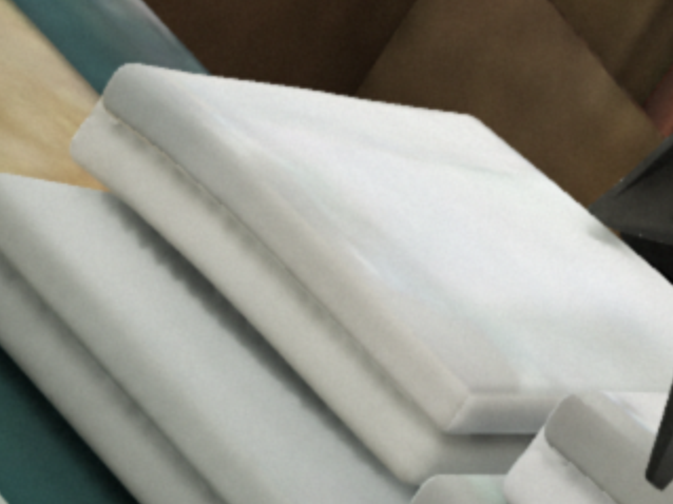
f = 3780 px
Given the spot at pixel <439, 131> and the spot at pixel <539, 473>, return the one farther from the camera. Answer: spot at pixel <439, 131>
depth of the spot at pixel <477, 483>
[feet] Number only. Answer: 3.7
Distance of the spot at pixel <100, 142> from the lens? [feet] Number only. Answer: 4.3
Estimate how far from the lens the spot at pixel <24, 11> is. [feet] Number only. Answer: 5.1
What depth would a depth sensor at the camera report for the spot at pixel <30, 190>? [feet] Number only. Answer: 4.1
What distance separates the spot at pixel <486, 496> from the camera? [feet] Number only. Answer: 3.7
